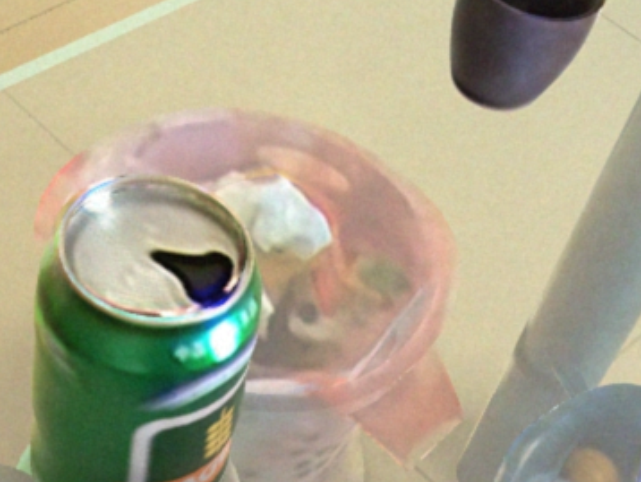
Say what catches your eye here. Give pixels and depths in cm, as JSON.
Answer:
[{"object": "green beer can", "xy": [147, 398], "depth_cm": 35.9}, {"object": "dark cup", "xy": [541, 11], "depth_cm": 62.0}]

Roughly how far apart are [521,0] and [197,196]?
287mm

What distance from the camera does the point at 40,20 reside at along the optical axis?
4.094 ft

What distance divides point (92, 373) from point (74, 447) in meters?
0.04

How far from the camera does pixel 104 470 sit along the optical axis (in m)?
0.39

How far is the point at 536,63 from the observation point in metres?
0.58

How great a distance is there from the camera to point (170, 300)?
14.02 inches

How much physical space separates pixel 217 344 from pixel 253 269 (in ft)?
0.08

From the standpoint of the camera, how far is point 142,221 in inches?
14.69

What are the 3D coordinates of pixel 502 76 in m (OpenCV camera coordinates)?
(0.079, -0.072, 0.585)

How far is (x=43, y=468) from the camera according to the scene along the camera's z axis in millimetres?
409

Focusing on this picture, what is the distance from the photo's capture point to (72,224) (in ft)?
1.21

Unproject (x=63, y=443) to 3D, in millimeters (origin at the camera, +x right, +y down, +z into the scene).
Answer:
(-77, 60, 387)

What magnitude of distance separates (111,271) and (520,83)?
0.28 meters

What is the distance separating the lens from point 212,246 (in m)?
0.37
